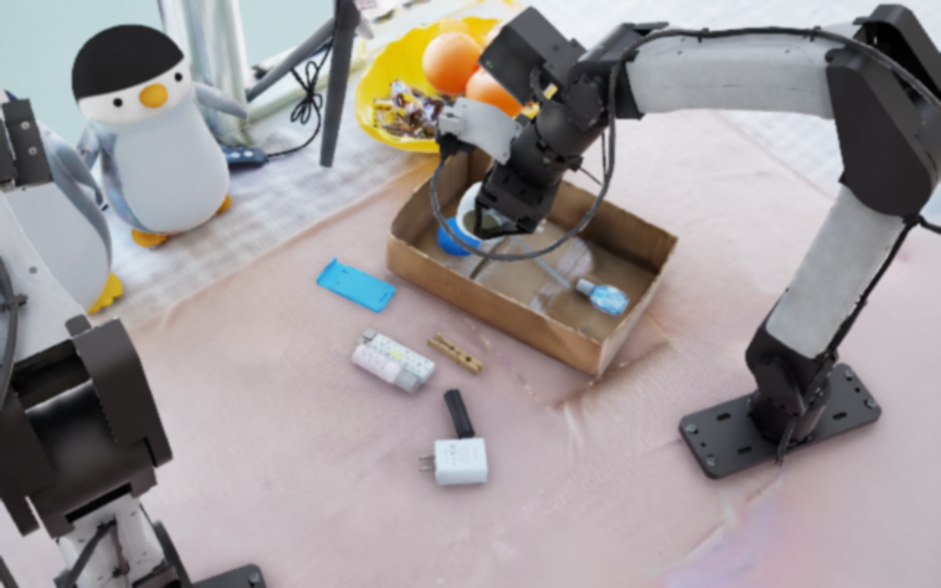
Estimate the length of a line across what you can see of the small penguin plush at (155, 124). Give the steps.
True size ≈ 22.2 cm
Edge pixels: (100, 31), (211, 216)
Size in pixels = √((211 - 100)² + (216 - 31)²) = 216 px
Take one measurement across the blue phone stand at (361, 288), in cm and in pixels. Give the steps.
True size ≈ 8.1 cm
Edge pixels: (323, 269), (387, 301)
Size in pixels = √((387 - 323)² + (301 - 269)²) = 72 px
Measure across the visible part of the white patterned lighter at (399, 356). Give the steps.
True size ≈ 8.2 cm
Edge pixels: (363, 336), (430, 374)
Size in pixels = √((430 - 363)² + (374 - 336)²) = 77 px
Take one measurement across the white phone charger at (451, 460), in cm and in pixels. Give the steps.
True size ≈ 4.1 cm
Edge pixels: (451, 439), (453, 483)
Size in pixels = √((453 - 451)² + (483 - 439)²) = 44 px
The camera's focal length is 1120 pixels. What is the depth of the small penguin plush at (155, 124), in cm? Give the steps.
Depth = focal length × true size / size in pixels = 1120 × 22.2 / 216 = 115.1 cm
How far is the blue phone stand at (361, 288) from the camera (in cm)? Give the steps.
Depth = focal length × true size / size in pixels = 1120 × 8.1 / 72 = 126.0 cm
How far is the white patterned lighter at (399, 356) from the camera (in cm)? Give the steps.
Depth = focal length × true size / size in pixels = 1120 × 8.2 / 77 = 119.3 cm
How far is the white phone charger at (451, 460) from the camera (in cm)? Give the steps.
Depth = focal length × true size / size in pixels = 1120 × 4.1 / 44 = 104.4 cm
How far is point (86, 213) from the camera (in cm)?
110.7
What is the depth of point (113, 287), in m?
1.178
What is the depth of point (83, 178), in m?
1.114
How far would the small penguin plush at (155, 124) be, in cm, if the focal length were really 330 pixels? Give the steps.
Depth = focal length × true size / size in pixels = 330 × 22.2 / 216 = 33.9 cm
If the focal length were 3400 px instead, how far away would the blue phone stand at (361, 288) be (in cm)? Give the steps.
Depth = focal length × true size / size in pixels = 3400 × 8.1 / 72 = 382.5 cm
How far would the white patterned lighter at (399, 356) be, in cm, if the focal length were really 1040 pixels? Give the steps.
Depth = focal length × true size / size in pixels = 1040 × 8.2 / 77 = 110.8 cm
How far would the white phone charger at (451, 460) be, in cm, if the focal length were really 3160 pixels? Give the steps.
Depth = focal length × true size / size in pixels = 3160 × 4.1 / 44 = 294.5 cm
